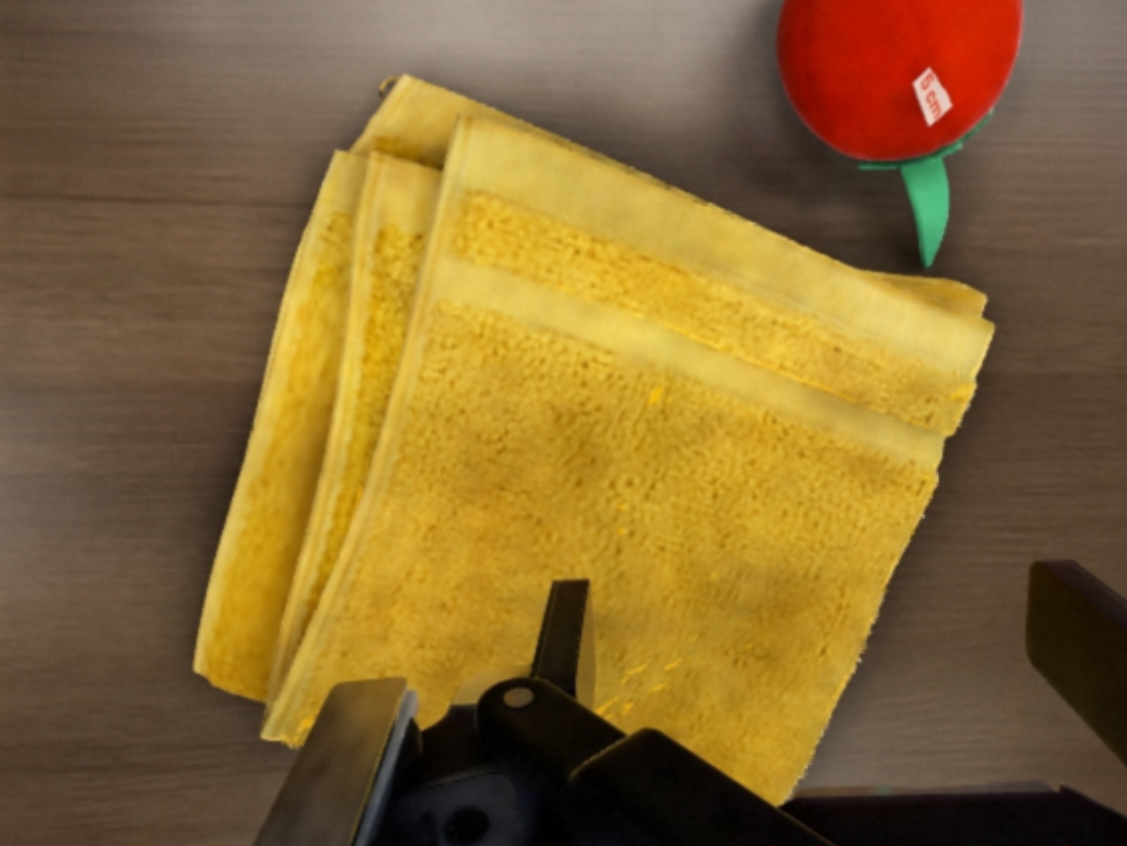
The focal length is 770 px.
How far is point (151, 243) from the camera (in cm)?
19.3
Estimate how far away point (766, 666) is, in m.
0.220
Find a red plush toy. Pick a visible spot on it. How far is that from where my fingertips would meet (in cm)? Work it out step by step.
Where the fingertips would meet: pixel (796, 583), depth ≈ 16.5 cm
Red plush toy: pixel (885, 18), depth ≈ 15.8 cm
Ahead = object depth − fingertip depth = 15.8 − 16.5 = -0.7 cm
Right of the fingertips ≈ 1.7 cm
Down from the fingertips ≈ -11.7 cm
Total distance = √(ahead² + right² + down²) = √((-0.7)² + 1.7² + (-11.7)²) = 11.8 cm
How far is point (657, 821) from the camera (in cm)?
7.7
